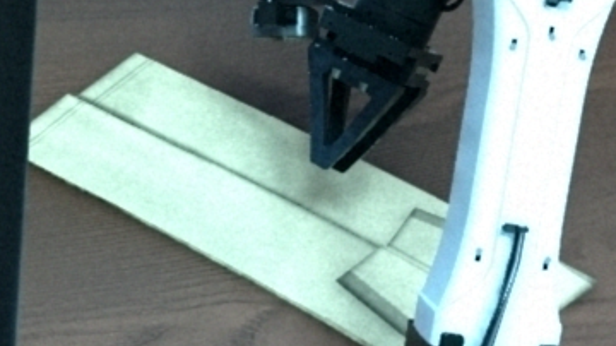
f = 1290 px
From the camera, how far is the point at 238,329?
A. 191.6 centimeters
B. 87.2 centimeters
C. 129.3 centimeters
D. 58.8 centimeters
Answer:
B. 87.2 centimeters
What distance separates the point at 238,67 from the camera?
A. 211.6 centimeters
B. 111.9 centimeters
Answer:
B. 111.9 centimeters
How much distance separates the camera from the point at 103,100?
A. 355.8 centimeters
B. 235.1 centimeters
C. 155.4 centimeters
D. 102.7 centimeters
Answer:
D. 102.7 centimeters
